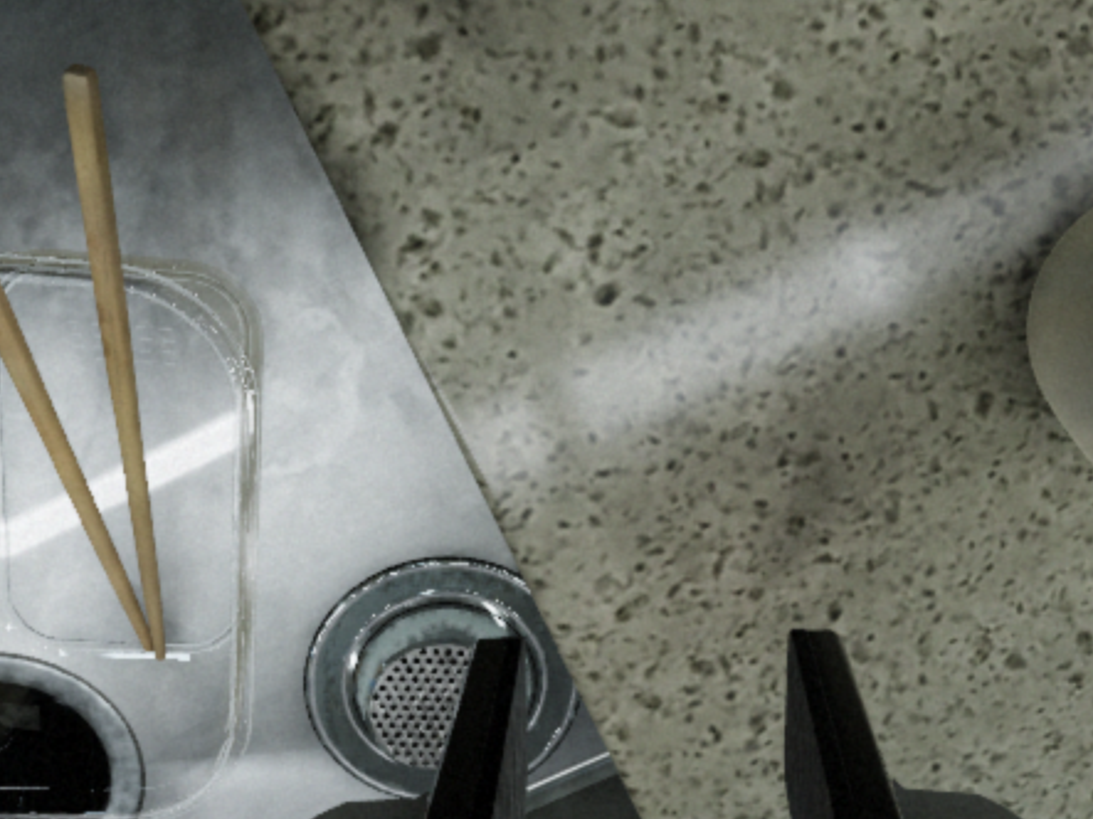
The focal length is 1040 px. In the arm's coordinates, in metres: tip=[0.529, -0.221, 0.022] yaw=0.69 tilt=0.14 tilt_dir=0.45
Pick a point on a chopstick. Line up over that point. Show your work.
Chopstick: at (87, 131)
Where the gripper would land: (573, 399)
Offset right in the image ≈ -0.117 m
Offset up in the image ≈ 0.061 m
Image right, in the arm's axes = (cos(yaw), sin(yaw)) = (cos(0.69), sin(0.69)) = (0.771, 0.637)
Image up, in the arm's axes = (-sin(yaw), cos(yaw)) = (-0.637, 0.771)
Move = offset right × image right + offset up × image up = -0.117 × (0.771, 0.637) + 0.061 × (-0.637, 0.771) = (-0.129, -0.027) m
Target = tip + move = (0.529, -0.221) + (-0.129, -0.027) = (0.400, -0.248) m
Distance to move = √((-0.129)² + (-0.027)²) = 0.132 m
Lined up before the move (within 0.02 m)? 0.132 ≥ 0.02, so no
